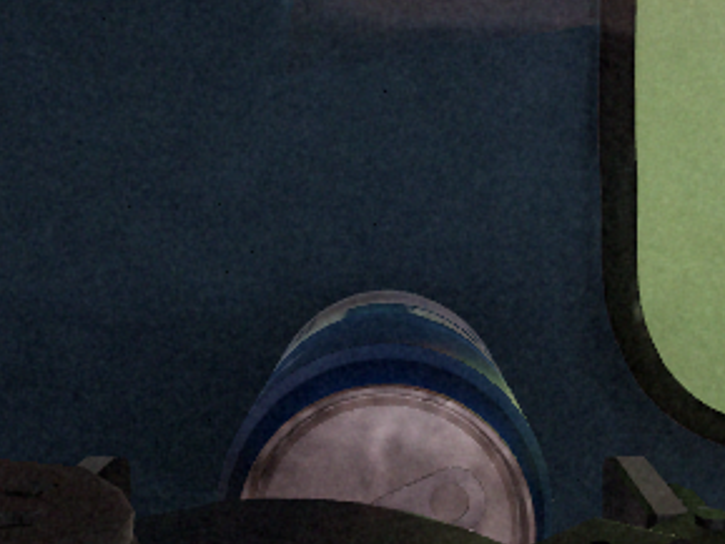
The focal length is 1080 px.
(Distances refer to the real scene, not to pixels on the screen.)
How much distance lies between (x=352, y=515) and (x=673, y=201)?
0.241 meters

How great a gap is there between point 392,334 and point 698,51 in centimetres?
13.6

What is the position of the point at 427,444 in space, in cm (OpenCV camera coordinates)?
(1.2, 3.1, 19.7)

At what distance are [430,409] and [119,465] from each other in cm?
5.5

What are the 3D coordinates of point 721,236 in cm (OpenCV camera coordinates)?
(10.0, -1.0, 29.7)

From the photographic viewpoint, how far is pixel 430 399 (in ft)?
0.631

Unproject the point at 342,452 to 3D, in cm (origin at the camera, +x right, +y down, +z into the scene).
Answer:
(-0.3, 3.2, 19.7)

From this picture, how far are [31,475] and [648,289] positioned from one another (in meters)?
0.289

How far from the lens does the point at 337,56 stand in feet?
0.978

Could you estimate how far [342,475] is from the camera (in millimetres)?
198

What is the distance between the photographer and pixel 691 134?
0.966 feet

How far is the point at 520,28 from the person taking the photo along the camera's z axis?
29.6 centimetres

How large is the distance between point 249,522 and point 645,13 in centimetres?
25.2

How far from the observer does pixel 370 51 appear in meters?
0.298

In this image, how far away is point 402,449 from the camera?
0.646 ft

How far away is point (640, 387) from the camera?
302 mm

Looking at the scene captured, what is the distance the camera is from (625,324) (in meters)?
0.299
